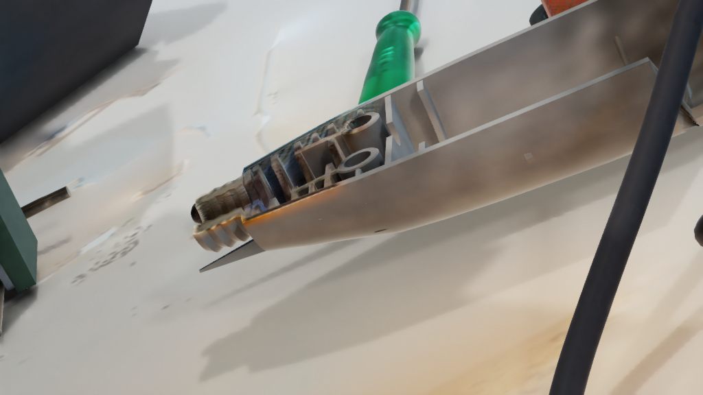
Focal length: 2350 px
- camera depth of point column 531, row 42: 48 cm
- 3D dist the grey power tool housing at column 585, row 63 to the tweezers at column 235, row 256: 8 cm
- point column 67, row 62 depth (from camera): 69 cm
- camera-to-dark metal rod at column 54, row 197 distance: 58 cm
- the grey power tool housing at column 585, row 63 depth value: 48 cm
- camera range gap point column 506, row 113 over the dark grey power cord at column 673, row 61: 9 cm
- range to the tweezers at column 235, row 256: 49 cm
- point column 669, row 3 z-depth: 47 cm
